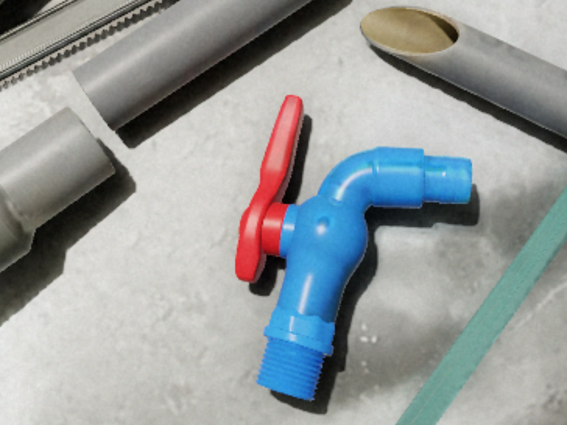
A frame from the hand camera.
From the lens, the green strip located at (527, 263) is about 27.6 cm away.
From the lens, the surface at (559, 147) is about 28.6 cm away.
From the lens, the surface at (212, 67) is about 29.4 cm away.
